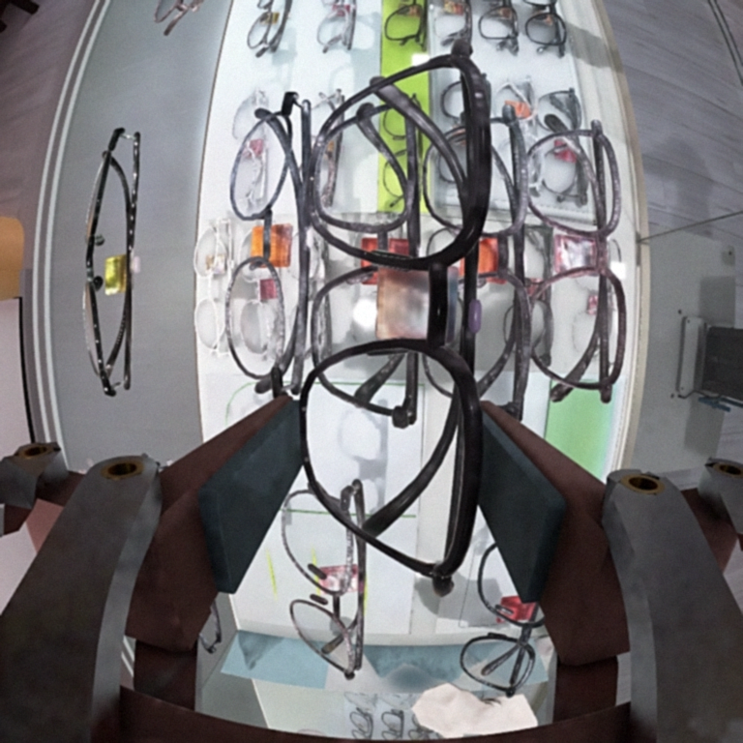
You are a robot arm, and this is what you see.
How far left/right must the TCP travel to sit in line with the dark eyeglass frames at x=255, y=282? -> 5.6 centimetres to the left, more or less.
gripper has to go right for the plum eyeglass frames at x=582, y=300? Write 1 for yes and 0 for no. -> 1
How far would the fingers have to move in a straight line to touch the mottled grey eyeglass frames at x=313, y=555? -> It measures 11.1 centimetres.
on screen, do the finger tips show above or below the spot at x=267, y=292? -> The finger tips appear below the spot at x=267, y=292 in the picture.
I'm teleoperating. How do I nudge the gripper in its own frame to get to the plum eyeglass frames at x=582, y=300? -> Go 9.2 centimetres to the right, 4.3 centimetres up and 5.8 centimetres forward.
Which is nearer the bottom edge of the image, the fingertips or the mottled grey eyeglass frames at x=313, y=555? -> The mottled grey eyeglass frames at x=313, y=555 is closer to the bottom edge than the fingertips.
